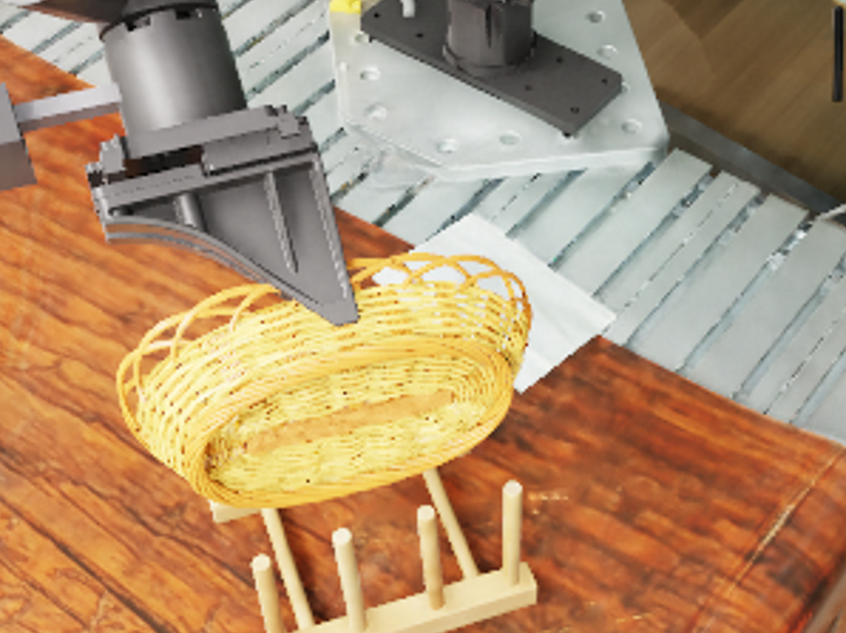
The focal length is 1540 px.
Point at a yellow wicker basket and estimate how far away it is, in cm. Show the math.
Pixel: (239, 478)
Endpoints: (130, 429), (527, 334)
Size in the image = sqrt((527 - 130)^2 + (429 - 334)^2) = 408 px
True size: about 20.0 cm
Depth = focal length * true size / size in the image = 1540 * 20.0 / 408 = 75.5 cm
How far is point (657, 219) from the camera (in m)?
1.083
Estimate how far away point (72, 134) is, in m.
1.104
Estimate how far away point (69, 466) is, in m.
0.917
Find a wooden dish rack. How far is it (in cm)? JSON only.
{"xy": [381, 623], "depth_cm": 84.1}
